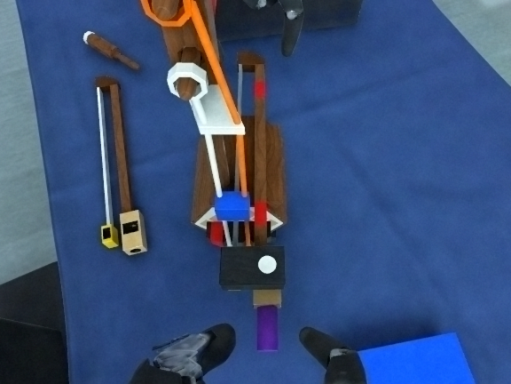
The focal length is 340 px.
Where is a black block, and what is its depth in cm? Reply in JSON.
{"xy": [237, 264], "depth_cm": 21.1}
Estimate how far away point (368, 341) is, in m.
0.30
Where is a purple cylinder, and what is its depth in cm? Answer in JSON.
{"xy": [263, 335], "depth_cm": 20.9}
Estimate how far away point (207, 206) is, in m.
0.27
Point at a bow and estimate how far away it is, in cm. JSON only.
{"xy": [134, 240], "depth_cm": 32.1}
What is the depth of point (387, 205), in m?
0.36
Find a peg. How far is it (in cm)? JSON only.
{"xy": [94, 44], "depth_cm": 44.4}
